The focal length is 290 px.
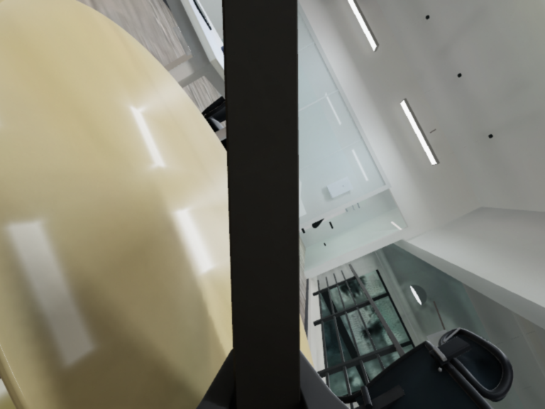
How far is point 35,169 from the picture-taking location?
0.498ft

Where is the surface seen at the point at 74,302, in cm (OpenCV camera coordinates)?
(-9.7, 4.7, 13.9)

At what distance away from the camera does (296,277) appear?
6.4 centimetres

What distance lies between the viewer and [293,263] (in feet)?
0.209

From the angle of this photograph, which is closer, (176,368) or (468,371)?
(176,368)

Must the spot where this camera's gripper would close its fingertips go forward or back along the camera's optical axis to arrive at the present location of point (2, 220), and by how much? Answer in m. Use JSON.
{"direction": "forward", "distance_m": 0.020}

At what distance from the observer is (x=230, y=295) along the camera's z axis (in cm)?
32.1

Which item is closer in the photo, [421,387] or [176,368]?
[176,368]

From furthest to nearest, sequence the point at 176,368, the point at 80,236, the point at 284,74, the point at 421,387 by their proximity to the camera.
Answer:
the point at 421,387 → the point at 176,368 → the point at 80,236 → the point at 284,74

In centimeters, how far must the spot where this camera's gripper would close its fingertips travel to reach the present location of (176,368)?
11.4

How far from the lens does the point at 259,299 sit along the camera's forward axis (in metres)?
0.064

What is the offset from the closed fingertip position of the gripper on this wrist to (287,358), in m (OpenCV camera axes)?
(0.007, -0.020, -0.039)

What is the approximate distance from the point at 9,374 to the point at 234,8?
0.141m

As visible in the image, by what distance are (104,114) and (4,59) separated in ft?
0.258

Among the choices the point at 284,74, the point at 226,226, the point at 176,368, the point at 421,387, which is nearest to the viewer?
the point at 284,74

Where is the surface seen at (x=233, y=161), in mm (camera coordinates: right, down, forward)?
(-8, -9, 61)

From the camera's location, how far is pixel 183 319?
219 mm

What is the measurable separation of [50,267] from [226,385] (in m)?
0.112

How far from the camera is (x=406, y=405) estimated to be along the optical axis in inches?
40.37

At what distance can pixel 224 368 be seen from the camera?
8.6cm

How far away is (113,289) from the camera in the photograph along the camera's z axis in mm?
167

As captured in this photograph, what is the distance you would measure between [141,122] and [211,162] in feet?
0.654

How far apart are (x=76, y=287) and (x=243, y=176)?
133 millimetres

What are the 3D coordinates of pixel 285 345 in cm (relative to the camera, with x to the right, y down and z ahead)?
(0.3, 3.1, 6.6)

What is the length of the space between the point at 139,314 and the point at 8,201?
9.2 cm

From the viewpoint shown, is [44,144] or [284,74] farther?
[44,144]

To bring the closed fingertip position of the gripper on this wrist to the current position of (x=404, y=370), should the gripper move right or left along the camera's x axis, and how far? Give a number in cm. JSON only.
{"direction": "right", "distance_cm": 51.4}
